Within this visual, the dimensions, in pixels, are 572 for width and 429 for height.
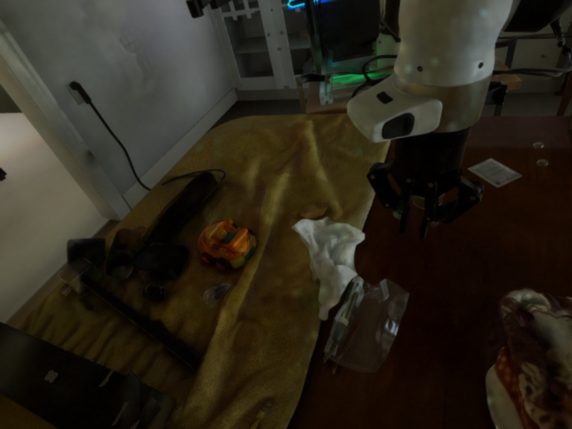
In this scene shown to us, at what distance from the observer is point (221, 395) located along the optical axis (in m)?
0.480

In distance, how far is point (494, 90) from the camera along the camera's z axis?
0.369 metres

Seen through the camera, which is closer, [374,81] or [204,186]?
[374,81]

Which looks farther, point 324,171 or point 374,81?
point 324,171

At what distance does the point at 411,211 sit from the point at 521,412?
382 millimetres

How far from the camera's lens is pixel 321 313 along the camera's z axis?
53.1 centimetres

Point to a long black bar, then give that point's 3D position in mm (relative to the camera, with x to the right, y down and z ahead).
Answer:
[83,275], at (-409, 124, 682)

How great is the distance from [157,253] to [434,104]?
584 mm

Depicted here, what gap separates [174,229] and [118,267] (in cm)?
15.2

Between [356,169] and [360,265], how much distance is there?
27.8cm

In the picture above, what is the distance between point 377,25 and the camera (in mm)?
1268

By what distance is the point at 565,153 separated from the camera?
70.6 centimetres

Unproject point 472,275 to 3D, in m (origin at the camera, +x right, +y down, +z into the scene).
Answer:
(0.303, 0.100, 0.549)

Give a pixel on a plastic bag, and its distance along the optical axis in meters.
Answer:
(369,324), 0.481 meters

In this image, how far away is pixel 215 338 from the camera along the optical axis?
53.7cm

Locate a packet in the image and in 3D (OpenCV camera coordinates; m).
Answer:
(496,178), at (0.430, -0.074, 0.691)

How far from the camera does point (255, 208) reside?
0.755 meters

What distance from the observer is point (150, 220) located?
2.725 ft

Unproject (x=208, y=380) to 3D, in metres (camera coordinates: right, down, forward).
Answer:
(-0.113, 0.241, 0.492)

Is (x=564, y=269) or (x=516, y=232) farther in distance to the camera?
(x=516, y=232)

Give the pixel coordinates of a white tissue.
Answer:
(320,240)
